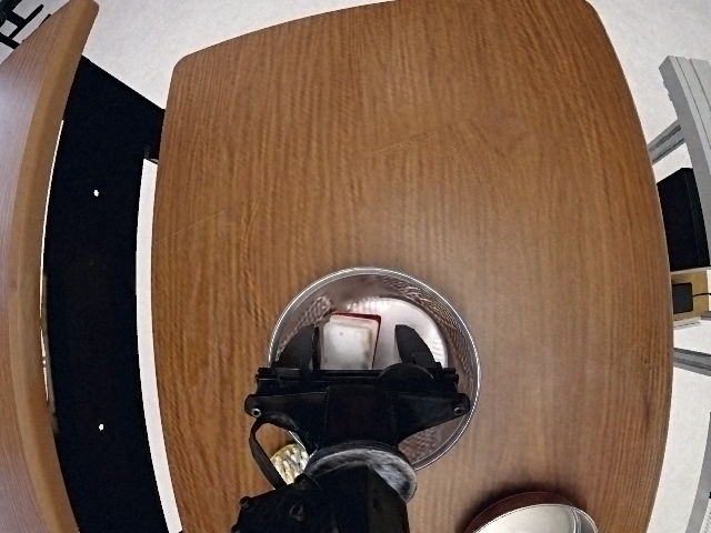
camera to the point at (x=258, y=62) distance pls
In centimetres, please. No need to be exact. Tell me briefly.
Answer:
Roughly 28 centimeters from the viewpoint.
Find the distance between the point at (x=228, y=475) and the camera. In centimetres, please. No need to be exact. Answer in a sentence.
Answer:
I'd say 25 centimeters.
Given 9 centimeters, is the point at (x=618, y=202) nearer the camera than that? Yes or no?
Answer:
No.
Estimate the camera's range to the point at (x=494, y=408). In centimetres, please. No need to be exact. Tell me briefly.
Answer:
Roughly 21 centimeters.
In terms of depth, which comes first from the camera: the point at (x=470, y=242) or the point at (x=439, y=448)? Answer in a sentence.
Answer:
The point at (x=439, y=448) is closer to the camera.
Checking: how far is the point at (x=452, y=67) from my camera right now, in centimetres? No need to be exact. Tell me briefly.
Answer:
Somewhere near 24 centimeters.
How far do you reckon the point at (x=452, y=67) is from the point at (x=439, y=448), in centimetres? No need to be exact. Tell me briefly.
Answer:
Around 25 centimeters, point to point.
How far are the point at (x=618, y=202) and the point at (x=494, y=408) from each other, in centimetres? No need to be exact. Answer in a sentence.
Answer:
My estimate is 16 centimeters.
